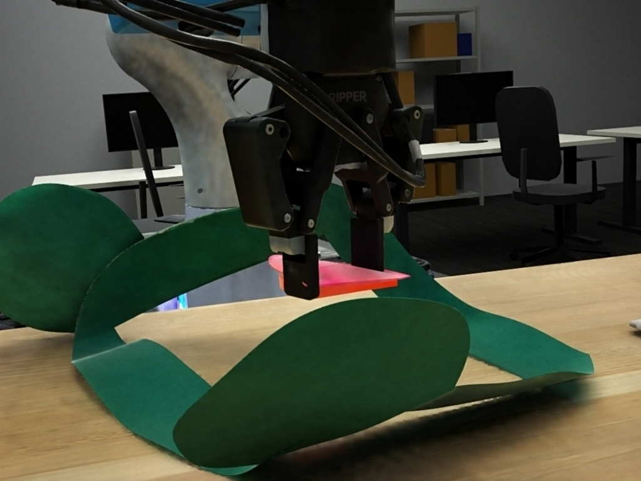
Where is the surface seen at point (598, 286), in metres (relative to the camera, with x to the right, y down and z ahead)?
(0.225, 0.037, 0.667)

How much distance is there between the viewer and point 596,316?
58.3cm

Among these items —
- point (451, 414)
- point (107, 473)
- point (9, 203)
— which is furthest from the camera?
point (9, 203)

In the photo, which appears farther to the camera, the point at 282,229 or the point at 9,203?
the point at 9,203

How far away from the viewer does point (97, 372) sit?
1.538 ft

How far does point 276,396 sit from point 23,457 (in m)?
0.16

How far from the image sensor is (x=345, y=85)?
17.89 inches

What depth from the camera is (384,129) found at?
0.50 meters

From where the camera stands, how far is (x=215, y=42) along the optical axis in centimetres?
34.8

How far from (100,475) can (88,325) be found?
208 mm

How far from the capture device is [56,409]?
17.77 inches

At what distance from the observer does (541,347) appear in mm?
488

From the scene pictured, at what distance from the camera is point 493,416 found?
1.368ft

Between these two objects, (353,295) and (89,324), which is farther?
(353,295)

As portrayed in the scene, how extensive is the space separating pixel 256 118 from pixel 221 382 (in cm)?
17.5

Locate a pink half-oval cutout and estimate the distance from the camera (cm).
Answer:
(334, 274), 47.8 cm

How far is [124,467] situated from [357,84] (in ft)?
0.78

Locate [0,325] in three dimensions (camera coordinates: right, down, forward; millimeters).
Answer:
(-306, 81, 788)
